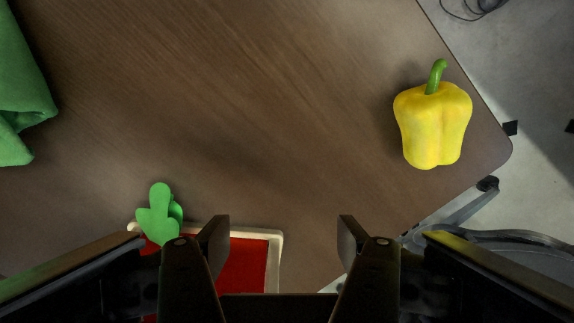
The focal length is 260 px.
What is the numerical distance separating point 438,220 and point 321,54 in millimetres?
1165

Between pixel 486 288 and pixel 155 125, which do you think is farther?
pixel 155 125

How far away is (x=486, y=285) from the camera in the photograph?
67 mm

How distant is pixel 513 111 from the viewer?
0.929 meters

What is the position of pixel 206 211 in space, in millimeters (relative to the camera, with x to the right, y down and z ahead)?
(-76, 47, 242)

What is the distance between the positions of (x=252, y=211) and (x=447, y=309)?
0.596 ft

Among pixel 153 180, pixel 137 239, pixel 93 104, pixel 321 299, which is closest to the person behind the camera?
pixel 321 299

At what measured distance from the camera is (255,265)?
0.213 meters

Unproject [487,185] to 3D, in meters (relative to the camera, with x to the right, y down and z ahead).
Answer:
(0.755, 0.091, 0.966)

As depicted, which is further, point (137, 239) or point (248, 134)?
point (248, 134)

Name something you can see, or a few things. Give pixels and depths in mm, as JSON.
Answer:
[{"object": "yellow bell pepper", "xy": [448, 111], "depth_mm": 163}]

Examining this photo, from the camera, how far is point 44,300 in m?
0.060

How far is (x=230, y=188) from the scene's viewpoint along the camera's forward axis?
0.763ft

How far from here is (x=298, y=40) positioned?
185mm

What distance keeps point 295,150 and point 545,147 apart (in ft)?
4.109

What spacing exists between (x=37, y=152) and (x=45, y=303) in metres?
0.222

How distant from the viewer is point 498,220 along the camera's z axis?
43.84 inches

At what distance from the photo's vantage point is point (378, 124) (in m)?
0.211
